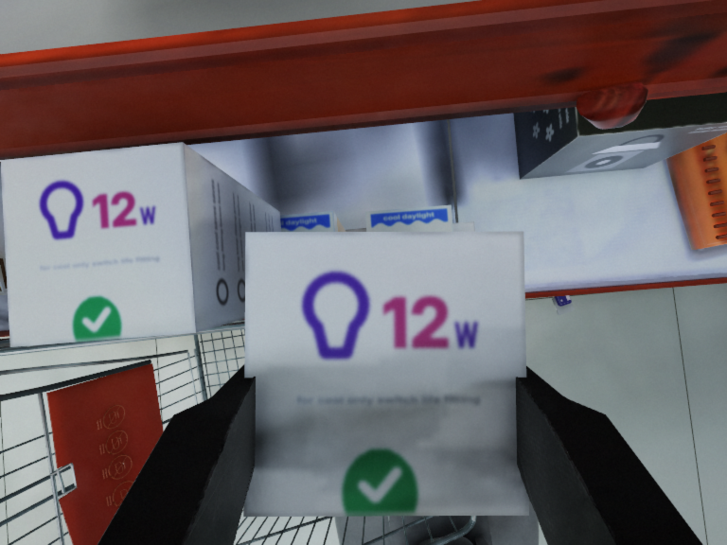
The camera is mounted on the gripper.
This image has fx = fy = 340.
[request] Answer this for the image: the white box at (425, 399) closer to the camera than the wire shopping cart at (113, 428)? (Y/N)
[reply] Y
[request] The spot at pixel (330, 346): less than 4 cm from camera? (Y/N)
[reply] N
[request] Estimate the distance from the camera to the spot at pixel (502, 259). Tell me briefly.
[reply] Somewhere near 7.9 cm.
